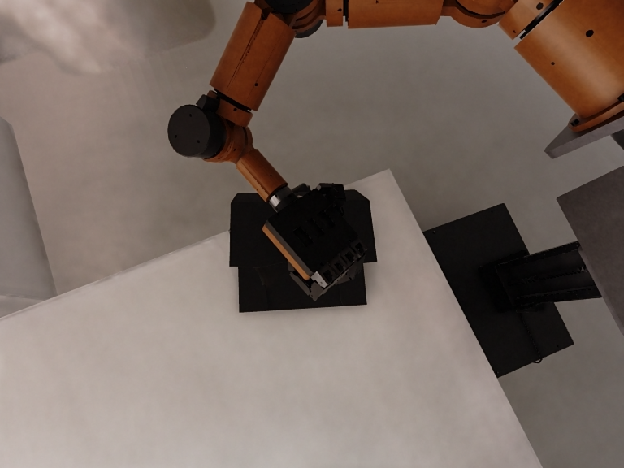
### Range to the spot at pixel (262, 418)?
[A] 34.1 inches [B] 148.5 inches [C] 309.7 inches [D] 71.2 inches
[A] 34.1 inches

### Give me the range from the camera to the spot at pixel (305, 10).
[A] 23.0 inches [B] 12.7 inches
[A] 23.0 inches

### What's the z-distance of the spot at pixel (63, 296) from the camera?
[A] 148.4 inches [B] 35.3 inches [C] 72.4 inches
[B] 35.3 inches

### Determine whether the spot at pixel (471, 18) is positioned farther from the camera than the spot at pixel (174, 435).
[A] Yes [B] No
[B] No

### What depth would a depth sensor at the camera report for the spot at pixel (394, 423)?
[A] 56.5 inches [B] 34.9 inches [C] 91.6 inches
[B] 34.9 inches

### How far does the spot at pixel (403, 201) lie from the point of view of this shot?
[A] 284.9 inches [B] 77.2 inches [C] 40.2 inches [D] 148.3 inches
[C] 40.2 inches

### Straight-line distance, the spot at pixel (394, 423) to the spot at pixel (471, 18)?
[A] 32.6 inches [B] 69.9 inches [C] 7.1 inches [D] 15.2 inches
[A] 32.6 inches

